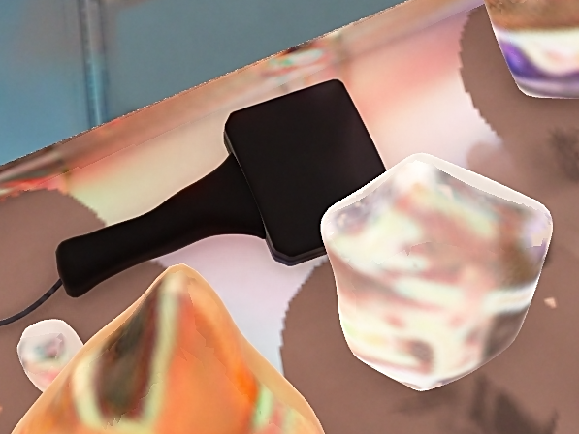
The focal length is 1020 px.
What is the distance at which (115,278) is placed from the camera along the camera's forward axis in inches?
29.09

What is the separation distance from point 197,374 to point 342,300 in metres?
0.127

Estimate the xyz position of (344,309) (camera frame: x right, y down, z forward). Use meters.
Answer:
(0.034, 0.057, 0.624)

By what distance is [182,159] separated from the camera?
30.26 inches

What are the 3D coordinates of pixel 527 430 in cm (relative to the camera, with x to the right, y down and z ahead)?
(15.5, 14.0, 67.4)

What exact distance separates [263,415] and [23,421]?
0.515 ft

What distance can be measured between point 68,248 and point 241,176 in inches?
5.19

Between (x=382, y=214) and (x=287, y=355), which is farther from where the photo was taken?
(x=287, y=355)

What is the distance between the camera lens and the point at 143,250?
712 mm

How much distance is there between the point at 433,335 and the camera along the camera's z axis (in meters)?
0.607

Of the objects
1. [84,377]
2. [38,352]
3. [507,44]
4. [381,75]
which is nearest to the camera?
[84,377]

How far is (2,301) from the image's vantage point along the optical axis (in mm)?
741

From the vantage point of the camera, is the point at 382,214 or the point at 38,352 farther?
the point at 38,352

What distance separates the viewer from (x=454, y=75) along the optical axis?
77.2 cm

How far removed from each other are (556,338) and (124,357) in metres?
0.310

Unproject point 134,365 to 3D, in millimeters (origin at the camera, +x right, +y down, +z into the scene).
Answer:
(-81, 78, 531)

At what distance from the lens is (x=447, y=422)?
0.681 meters

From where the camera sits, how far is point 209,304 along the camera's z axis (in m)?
0.523

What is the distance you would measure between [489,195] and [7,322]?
1.184 ft

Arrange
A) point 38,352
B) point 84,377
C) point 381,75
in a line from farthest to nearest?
point 381,75 > point 38,352 > point 84,377

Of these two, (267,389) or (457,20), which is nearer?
(267,389)

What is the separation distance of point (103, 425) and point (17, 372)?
0.191 meters

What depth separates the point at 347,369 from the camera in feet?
2.294
